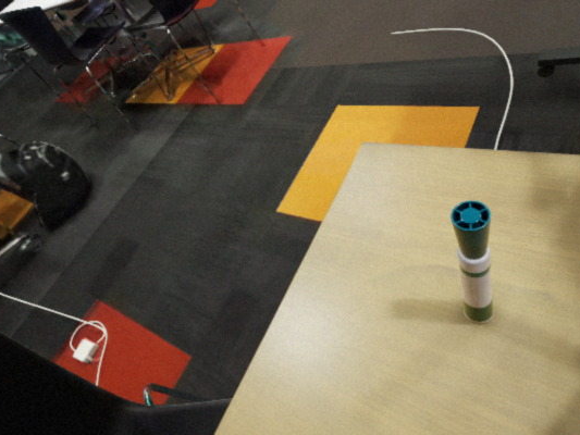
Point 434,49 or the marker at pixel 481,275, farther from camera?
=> point 434,49
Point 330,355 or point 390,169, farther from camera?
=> point 390,169
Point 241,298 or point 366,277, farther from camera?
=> point 241,298
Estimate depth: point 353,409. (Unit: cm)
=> 27.2
